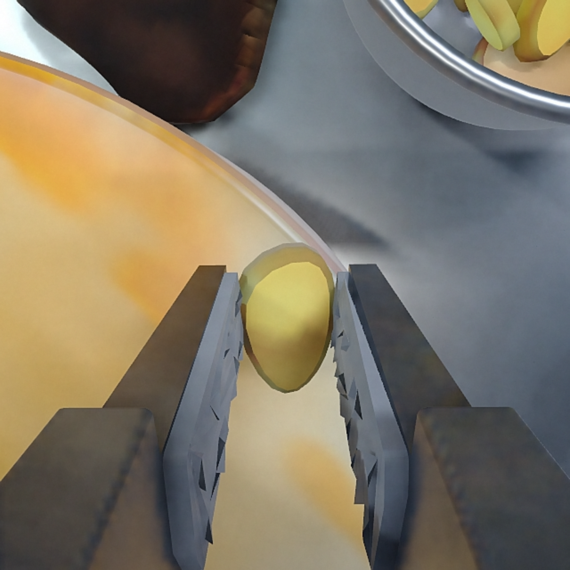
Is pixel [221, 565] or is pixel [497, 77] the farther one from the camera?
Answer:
pixel [221, 565]
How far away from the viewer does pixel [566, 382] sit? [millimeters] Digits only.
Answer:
191
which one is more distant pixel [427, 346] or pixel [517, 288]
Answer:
pixel [517, 288]
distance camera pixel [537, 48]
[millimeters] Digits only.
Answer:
154
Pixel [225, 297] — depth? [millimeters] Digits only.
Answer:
61
